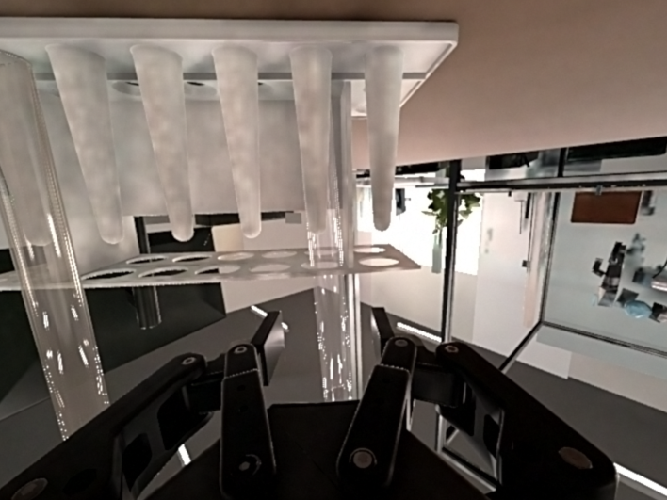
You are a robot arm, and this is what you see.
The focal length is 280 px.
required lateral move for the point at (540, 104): right
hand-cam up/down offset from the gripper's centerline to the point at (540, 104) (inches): up by 5.2
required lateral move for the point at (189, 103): left
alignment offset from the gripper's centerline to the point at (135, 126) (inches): left by 4.1, up by 4.3
